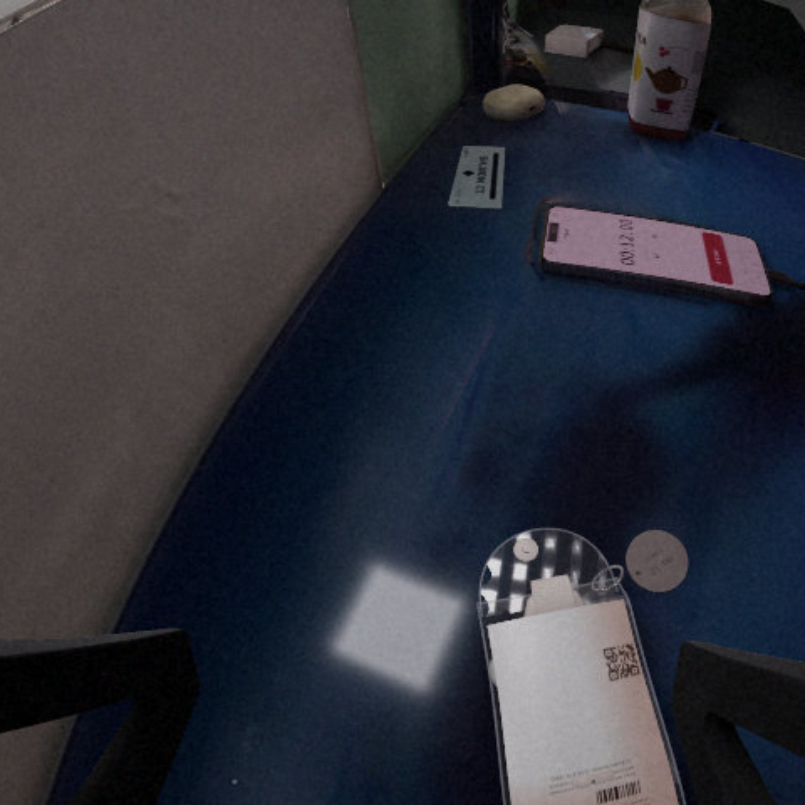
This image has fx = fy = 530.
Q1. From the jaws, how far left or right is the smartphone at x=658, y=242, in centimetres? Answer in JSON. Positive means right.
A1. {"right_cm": 13.3}

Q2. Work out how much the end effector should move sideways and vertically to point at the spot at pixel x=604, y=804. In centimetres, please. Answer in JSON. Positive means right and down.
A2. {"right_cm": 5.7, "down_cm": 10.8}

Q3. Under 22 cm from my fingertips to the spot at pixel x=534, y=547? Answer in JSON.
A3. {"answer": true}

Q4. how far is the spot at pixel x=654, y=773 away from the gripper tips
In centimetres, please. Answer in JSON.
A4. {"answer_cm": 14.5}

